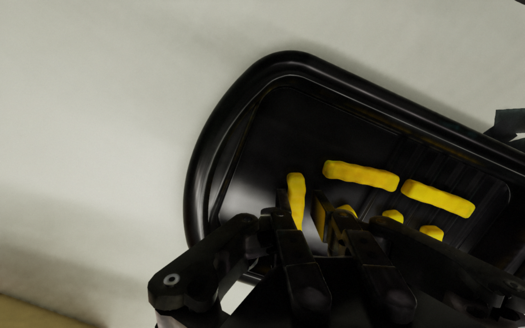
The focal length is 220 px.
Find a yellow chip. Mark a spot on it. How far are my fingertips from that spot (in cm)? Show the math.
Where the fingertips would meet: at (297, 201), depth ≈ 16.6 cm
Yellow chip: at (431, 193), depth ≈ 15.4 cm
Forward = object depth − fingertip depth = 15.4 − 16.6 = -1.2 cm
Right of the fingertips ≈ 9.3 cm
Down from the fingertips ≈ -0.8 cm
Straight-line distance = √(forward² + right² + down²) = √((-1.2)² + 9.3² + (-0.8)²) = 9.4 cm
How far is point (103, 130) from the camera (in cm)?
15.3
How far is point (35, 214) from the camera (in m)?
0.170
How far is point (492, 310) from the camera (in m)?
0.072
